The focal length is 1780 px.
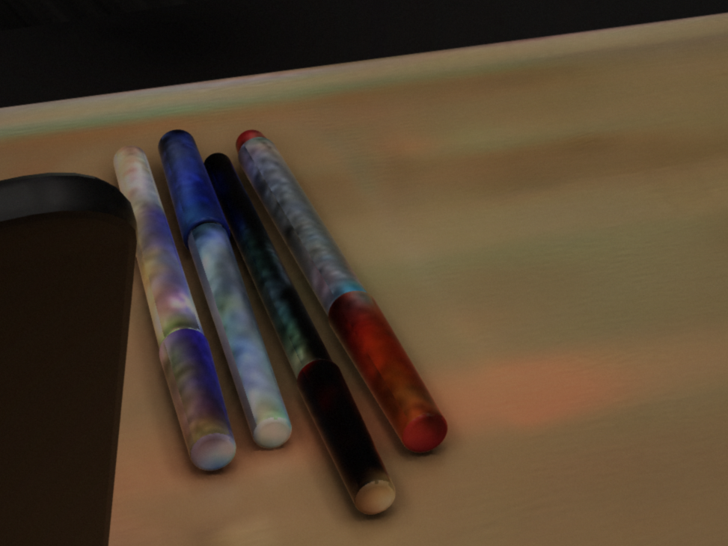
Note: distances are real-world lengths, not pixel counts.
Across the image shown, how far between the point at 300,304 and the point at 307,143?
0.101 meters

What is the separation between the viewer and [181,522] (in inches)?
15.33

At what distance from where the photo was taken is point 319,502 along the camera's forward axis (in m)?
0.394

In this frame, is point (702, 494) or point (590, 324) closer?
point (702, 494)

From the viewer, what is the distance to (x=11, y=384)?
165mm

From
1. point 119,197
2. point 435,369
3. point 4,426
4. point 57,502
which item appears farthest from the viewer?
point 435,369

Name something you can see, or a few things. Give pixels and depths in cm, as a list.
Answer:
- blue-capped pen (224, 304): 44.4 cm
- red-capped grey pen (256, 165): 50.4 cm
- black pen (316, 360): 42.1 cm

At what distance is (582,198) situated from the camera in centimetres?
50.6

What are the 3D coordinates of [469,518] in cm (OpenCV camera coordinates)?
(2.3, 5.4, 38.9)

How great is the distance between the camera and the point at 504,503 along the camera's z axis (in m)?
0.393

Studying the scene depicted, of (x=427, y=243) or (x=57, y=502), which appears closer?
(x=57, y=502)

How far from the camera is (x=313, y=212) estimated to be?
480mm

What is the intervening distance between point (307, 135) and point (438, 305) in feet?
0.333

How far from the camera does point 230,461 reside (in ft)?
1.335

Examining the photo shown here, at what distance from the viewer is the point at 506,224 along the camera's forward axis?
1.623 feet

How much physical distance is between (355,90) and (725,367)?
179 millimetres

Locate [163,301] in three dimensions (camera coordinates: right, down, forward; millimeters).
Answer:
(-50, 7, 444)

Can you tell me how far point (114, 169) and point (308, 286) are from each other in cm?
8.7
